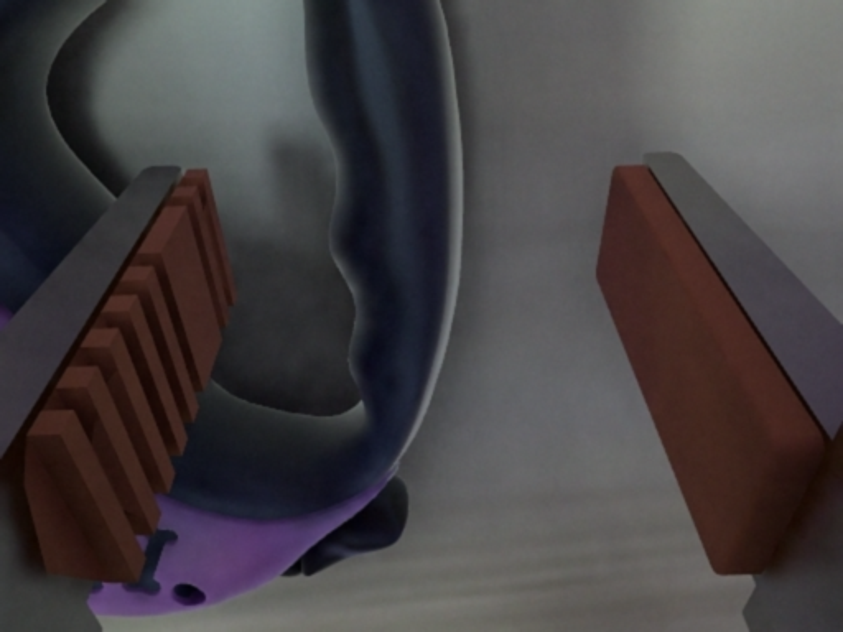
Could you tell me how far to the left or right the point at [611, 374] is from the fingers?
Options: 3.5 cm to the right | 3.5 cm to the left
3.5 cm to the right
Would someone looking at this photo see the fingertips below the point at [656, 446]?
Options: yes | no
no
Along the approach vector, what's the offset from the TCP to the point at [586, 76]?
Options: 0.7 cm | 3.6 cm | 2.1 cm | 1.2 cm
3.6 cm
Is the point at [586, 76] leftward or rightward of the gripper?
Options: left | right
right
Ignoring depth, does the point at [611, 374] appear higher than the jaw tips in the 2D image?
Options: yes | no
no
